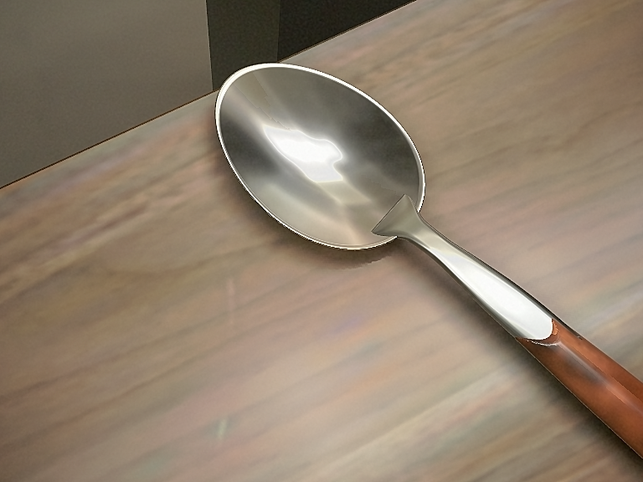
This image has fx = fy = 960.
[request] Depth to the spoon near (308, 115), please.
A) 4.3 cm
B) 14.7 cm
C) 7.9 cm
D) 27.3 cm
[reply] D) 27.3 cm
[request] Depth to point (2, 94), please.
A) 17.0 cm
B) 63.2 cm
C) 32.8 cm
D) 121.8 cm
[reply] D) 121.8 cm
[request] Depth to point (426, 294), please.
A) 26.3 cm
B) 15.4 cm
[reply] A) 26.3 cm
